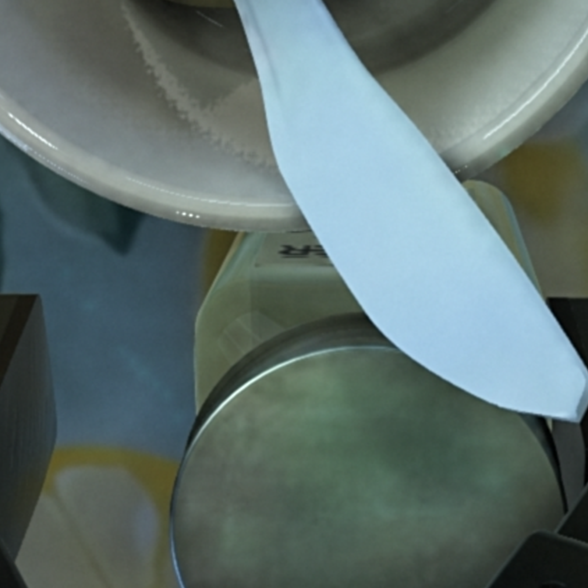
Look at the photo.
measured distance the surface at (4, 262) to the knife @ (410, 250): 13.0 centimetres
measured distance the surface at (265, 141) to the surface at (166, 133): 1.4 centimetres
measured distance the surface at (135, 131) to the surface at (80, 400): 9.9 centimetres
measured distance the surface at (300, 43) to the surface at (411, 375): 4.0 centimetres
